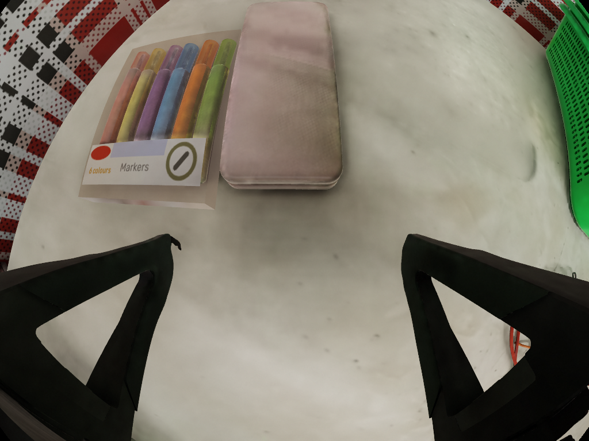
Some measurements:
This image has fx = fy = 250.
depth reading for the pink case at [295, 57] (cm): 13.9
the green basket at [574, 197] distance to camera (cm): 13.2
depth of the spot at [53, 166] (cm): 15.1
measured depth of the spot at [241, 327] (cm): 13.4
